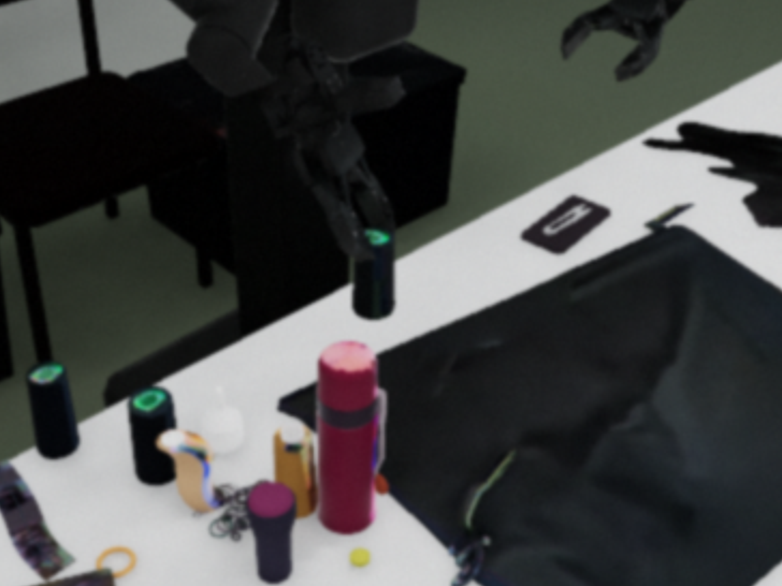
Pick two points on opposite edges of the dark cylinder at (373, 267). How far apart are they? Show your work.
Physical span ~ 12.1 cm
Opposite edges: (373, 225), (373, 319)
Span in the image = 319 - 225 = 94 px
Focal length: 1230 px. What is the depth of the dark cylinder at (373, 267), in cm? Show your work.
Distance = focal length * physical span / span in the image = 1230 * 12.1 / 94 = 158.3 cm
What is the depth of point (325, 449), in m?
1.351
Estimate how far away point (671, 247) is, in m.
1.917
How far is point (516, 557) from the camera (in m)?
1.376
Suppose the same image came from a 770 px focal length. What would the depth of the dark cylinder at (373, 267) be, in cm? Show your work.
Distance = focal length * physical span / span in the image = 770 * 12.1 / 94 = 99.1 cm
